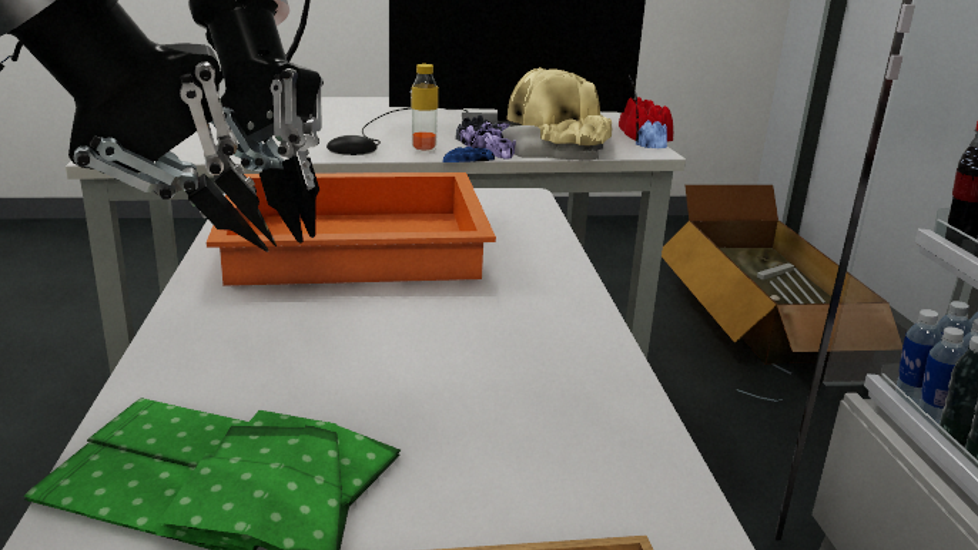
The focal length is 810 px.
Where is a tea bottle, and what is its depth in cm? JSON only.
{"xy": [426, 83], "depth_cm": 159.2}
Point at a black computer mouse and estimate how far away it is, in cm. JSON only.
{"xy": [357, 141], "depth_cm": 160.1}
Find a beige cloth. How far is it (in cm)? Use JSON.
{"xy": [553, 103], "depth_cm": 166.0}
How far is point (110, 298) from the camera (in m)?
1.604
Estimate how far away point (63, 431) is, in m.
2.013
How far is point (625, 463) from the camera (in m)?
0.757
